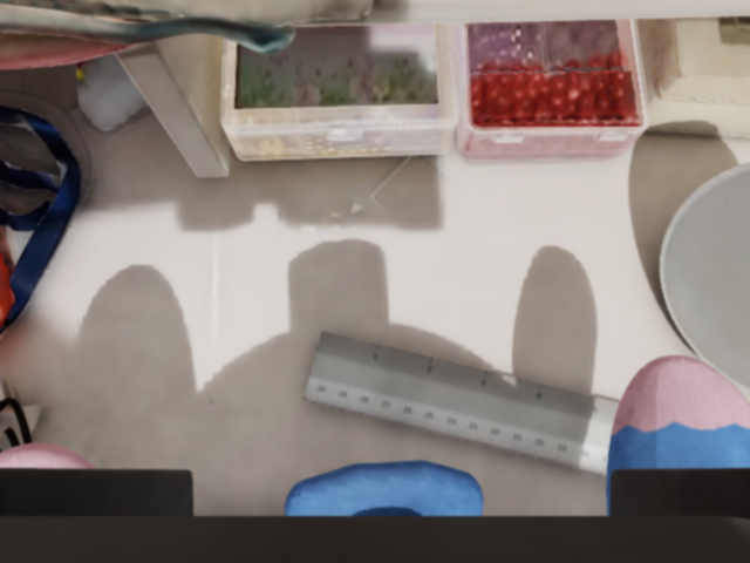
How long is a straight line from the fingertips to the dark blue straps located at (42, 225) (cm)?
24.7 centimeters.
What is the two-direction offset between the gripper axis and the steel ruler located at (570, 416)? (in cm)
Right 8.3 centimeters, then down 3.2 centimeters.
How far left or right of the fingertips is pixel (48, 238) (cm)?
Left 15.8 centimeters.
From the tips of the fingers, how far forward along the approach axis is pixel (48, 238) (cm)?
18.0 centimeters.
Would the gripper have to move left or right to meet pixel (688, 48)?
Right.
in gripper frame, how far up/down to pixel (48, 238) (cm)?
Up 4.8 centimeters.
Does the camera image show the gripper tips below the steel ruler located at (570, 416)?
Yes.
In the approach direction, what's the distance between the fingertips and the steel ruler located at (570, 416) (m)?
0.162 meters.
